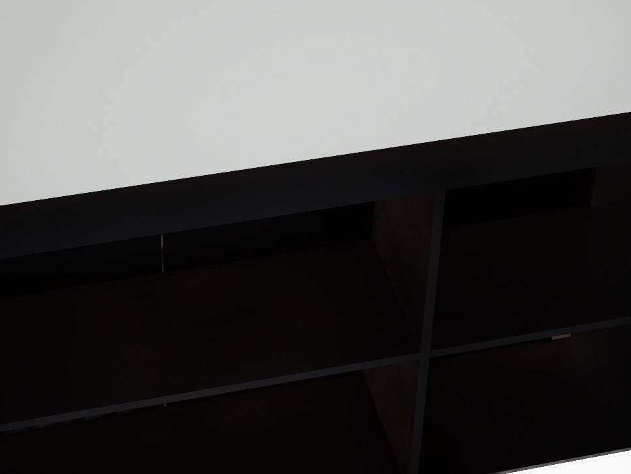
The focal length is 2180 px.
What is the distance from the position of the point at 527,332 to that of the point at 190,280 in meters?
0.624

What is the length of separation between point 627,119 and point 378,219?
1.945ft

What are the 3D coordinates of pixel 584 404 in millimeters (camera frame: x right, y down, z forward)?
(534, 332, 4315)

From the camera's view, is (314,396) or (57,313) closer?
(57,313)

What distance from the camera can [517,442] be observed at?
4234 millimetres

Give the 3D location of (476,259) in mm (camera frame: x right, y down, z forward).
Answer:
(302, 42, 4072)

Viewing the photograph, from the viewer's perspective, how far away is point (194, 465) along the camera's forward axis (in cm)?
416.5

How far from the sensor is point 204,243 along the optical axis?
13.162ft

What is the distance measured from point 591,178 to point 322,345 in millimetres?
658

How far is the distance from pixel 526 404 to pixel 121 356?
89.4 centimetres

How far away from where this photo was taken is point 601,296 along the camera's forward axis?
4.010 m

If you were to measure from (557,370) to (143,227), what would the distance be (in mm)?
1192

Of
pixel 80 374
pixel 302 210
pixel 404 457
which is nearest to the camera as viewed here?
pixel 302 210

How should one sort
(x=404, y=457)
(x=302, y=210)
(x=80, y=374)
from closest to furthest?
(x=302, y=210)
(x=80, y=374)
(x=404, y=457)

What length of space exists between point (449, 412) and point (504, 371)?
0.164 meters

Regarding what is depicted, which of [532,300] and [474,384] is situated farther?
[474,384]

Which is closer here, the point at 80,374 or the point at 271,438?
the point at 80,374

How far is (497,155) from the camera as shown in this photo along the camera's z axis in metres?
3.611

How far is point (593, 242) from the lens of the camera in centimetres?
411.8

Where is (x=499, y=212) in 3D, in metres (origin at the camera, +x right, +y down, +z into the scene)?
(0.353, -0.046, 4.161)

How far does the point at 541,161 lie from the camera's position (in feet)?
11.970

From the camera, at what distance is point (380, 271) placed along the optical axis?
4039 mm

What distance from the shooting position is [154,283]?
13.111 ft
